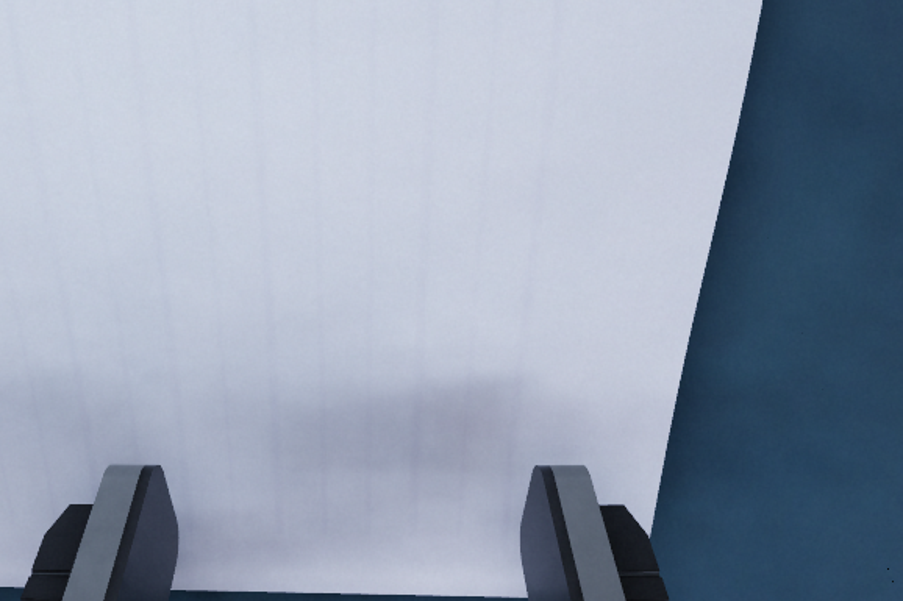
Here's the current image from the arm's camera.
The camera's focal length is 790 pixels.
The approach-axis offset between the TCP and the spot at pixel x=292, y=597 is one centimetre.
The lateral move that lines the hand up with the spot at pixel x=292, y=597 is one centimetre left.
